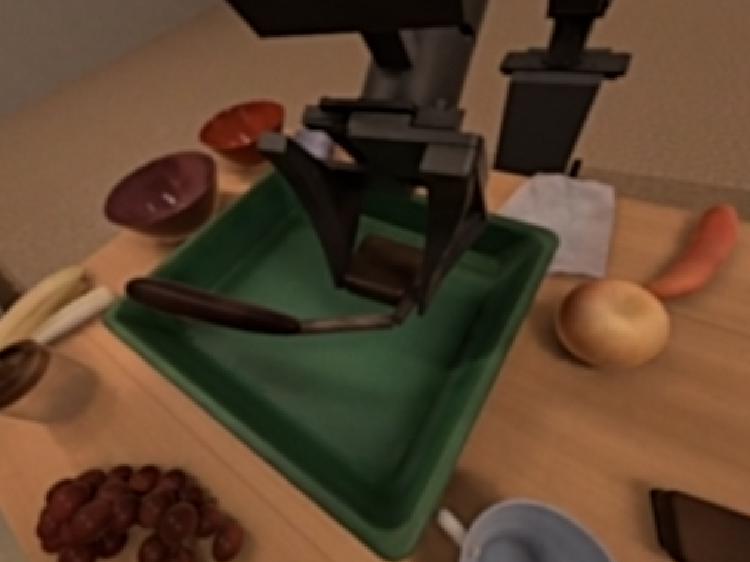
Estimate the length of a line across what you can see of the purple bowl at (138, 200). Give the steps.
Actual span: about 15.4 cm
Edge pixels: (106, 195), (218, 195)
Span in the image = 218 - 106 = 112 px
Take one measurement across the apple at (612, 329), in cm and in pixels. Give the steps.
Actual span: about 6.6 cm
Edge pixels: (612, 279), (612, 366)
Span in the image = 366 - 279 = 87 px
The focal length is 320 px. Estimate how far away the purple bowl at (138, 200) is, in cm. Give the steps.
Distance = focal length * actual span / span in the image = 320 * 15.4 / 112 = 44.0 cm
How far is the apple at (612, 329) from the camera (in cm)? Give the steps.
Distance = focal length * actual span / span in the image = 320 * 6.6 / 87 = 24.3 cm
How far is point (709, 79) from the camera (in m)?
1.206
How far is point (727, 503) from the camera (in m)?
0.206
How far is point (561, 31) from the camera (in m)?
0.517
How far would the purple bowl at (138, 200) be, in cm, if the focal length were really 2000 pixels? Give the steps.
Distance = focal length * actual span / span in the image = 2000 * 15.4 / 112 = 275.0 cm
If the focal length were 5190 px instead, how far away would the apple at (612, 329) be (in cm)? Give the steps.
Distance = focal length * actual span / span in the image = 5190 * 6.6 / 87 = 393.7 cm
